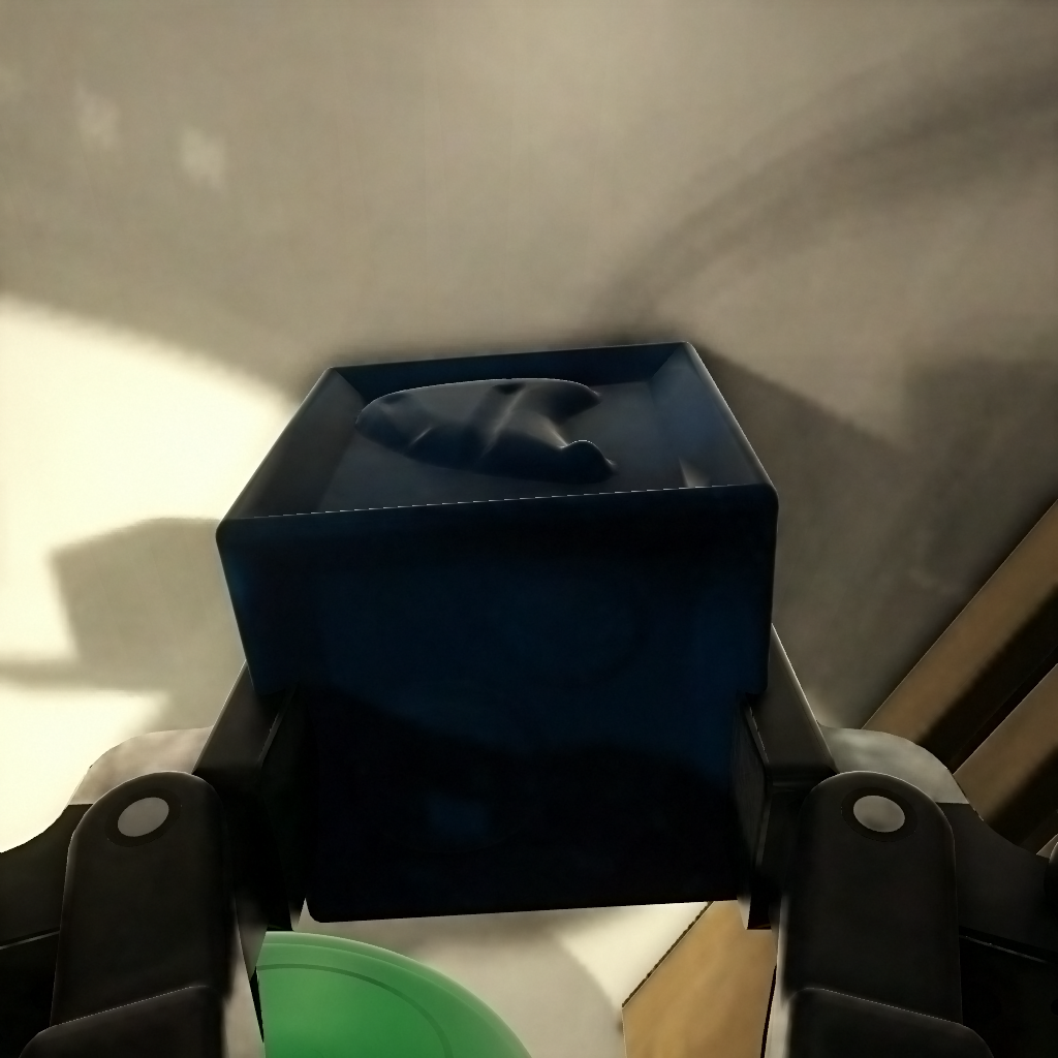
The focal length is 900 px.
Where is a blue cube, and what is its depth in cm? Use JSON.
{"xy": [454, 537], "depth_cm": 8.7}
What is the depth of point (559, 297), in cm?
12.9
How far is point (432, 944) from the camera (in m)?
0.191
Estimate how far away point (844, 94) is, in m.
0.117
